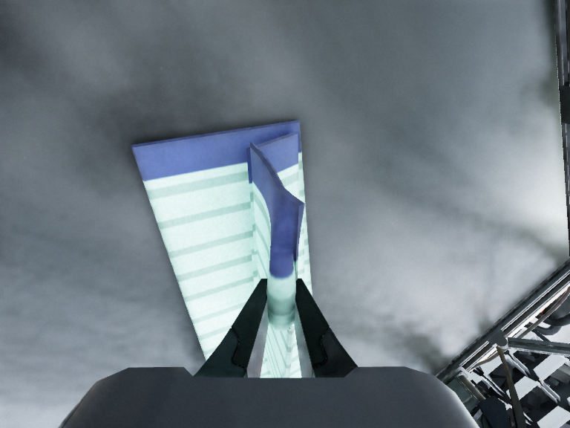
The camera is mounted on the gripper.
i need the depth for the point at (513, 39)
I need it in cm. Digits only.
25.7
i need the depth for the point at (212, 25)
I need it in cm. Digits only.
16.9
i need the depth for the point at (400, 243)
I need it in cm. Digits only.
34.4
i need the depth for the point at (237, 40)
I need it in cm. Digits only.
17.7
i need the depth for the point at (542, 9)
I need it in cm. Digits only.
25.3
